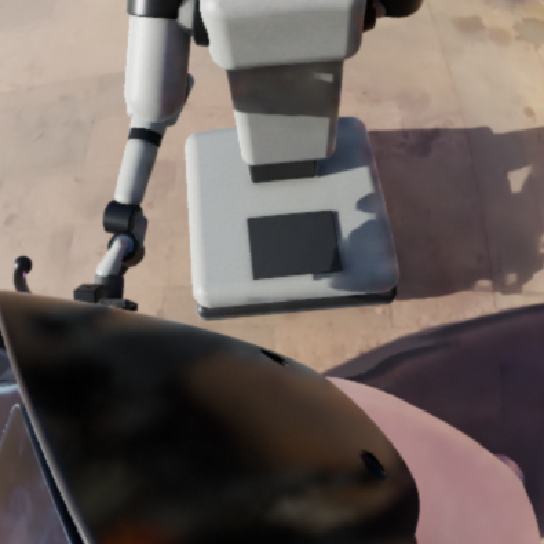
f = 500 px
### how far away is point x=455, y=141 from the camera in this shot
1.44m.

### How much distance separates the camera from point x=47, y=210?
1.40m.

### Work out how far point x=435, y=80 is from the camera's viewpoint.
1.53m.

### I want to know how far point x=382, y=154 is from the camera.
1.42m.

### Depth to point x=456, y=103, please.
1.49m.

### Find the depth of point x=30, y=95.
1.58m.

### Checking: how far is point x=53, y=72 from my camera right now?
1.62m.

